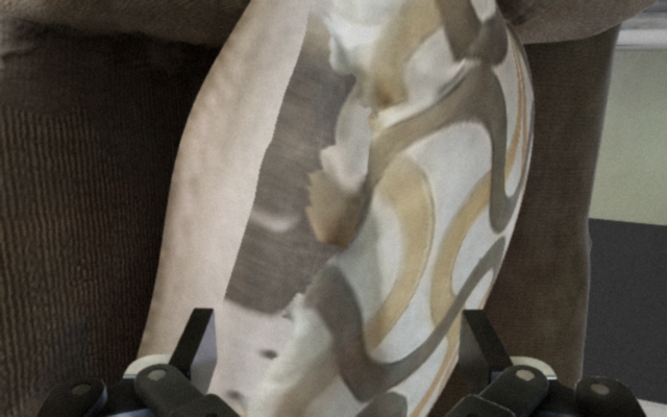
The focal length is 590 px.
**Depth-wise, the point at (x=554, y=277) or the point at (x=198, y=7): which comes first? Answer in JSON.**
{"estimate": "point at (x=198, y=7)"}

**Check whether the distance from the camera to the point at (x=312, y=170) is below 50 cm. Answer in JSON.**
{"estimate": true}

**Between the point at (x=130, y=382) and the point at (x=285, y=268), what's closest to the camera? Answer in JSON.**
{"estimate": "point at (x=130, y=382)"}

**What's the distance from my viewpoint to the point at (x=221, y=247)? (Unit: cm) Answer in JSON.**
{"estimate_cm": 23.2}

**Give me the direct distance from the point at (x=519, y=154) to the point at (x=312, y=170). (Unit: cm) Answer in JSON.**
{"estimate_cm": 18.3}

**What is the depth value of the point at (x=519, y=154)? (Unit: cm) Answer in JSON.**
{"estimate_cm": 35.6}

